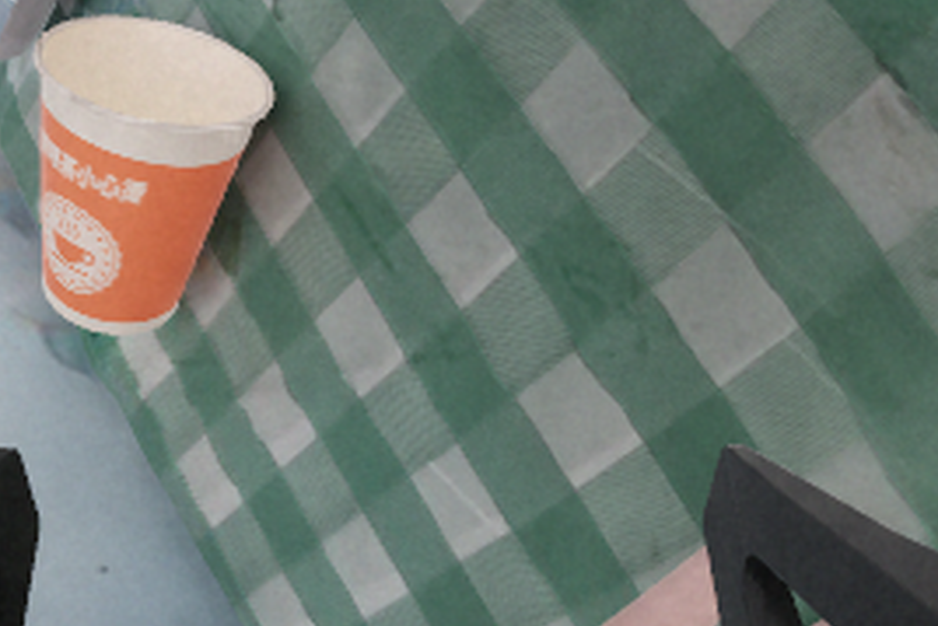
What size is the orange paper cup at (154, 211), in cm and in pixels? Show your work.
True span ≈ 12.8 cm
Endpoints: (154, 20), (154, 327)
Span in the image = 327 − 20 = 307 px
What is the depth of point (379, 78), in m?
0.328
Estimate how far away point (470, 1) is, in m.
0.300
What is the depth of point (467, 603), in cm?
32.2
